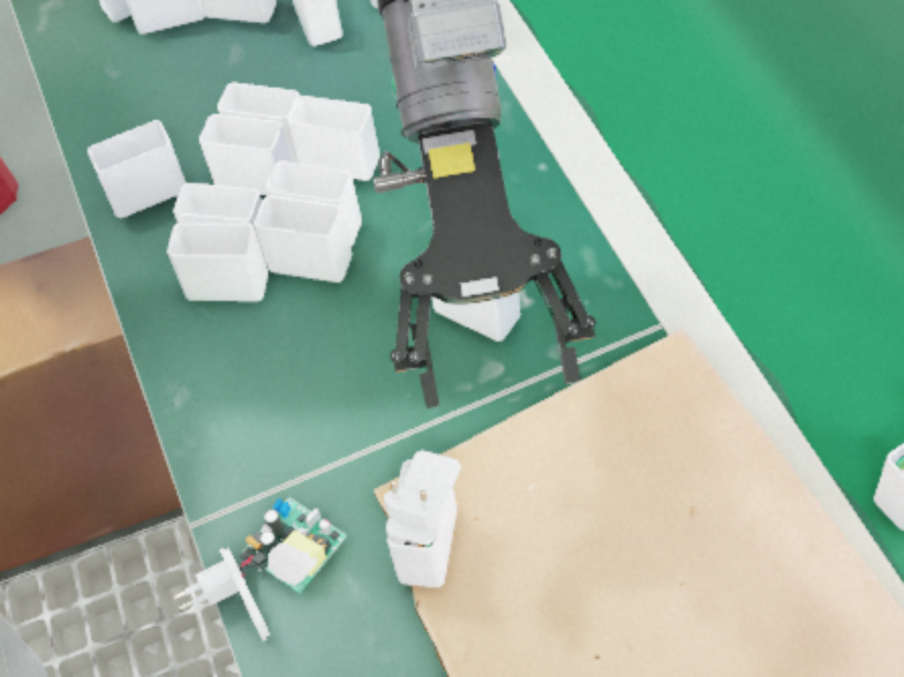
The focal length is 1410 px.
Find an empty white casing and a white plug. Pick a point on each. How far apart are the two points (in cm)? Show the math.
Empty white casing: pixel (321, 1), depth ~ 115.8 cm
White plug: pixel (423, 480), depth ~ 86.5 cm
Difference in the image plane ~ 36.2 cm
Depth difference = 115.8 - 86.5 = 29.3 cm
Total distance = sqrt(difference in the image plane**2 + depth difference**2) = sqrt(36.2**2 + 29.3**2) = 46.6 cm
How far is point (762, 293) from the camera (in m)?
1.013
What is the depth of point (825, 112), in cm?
111.0
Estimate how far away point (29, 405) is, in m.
1.538
